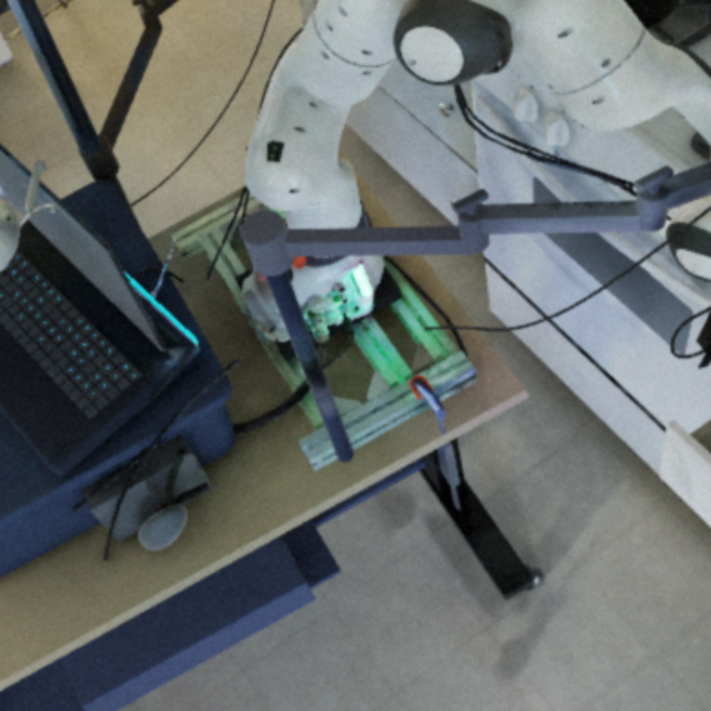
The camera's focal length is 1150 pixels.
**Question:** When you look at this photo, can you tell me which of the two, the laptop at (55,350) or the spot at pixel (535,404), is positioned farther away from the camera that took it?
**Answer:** the spot at pixel (535,404)

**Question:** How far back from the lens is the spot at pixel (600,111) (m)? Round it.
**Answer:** roughly 1.2 meters

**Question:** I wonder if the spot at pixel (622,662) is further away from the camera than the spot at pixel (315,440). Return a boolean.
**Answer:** true

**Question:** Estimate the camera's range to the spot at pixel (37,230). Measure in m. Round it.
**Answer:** roughly 1.7 meters

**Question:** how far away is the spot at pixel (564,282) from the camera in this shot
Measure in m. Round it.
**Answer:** roughly 2.2 meters

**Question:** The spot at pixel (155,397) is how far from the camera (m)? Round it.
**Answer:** roughly 1.5 meters

